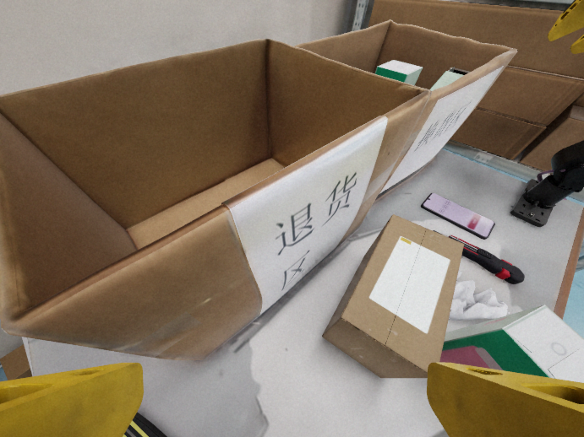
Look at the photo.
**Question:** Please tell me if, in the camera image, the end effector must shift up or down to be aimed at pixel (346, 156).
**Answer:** up

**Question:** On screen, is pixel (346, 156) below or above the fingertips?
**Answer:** above

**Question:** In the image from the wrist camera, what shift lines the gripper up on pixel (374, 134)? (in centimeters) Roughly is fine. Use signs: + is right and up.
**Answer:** (10, 16)

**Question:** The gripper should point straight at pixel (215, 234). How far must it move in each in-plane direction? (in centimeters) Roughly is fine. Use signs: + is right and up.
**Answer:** (-5, 5)

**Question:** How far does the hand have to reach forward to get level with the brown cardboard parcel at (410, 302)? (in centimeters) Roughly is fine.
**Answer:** 19

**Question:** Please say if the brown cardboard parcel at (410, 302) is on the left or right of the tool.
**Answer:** right

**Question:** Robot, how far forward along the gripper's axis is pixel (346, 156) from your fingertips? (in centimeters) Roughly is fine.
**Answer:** 15

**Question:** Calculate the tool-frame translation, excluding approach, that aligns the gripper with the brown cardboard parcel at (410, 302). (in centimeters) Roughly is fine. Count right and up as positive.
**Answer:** (17, -4)

